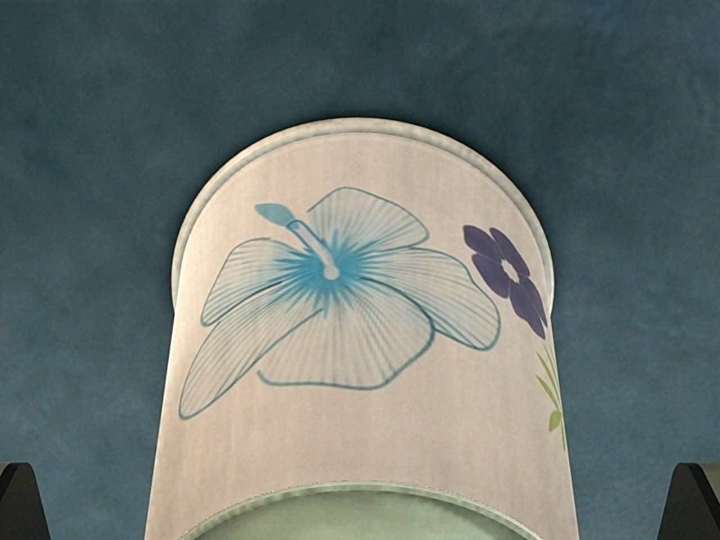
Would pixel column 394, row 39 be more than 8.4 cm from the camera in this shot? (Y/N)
Y.

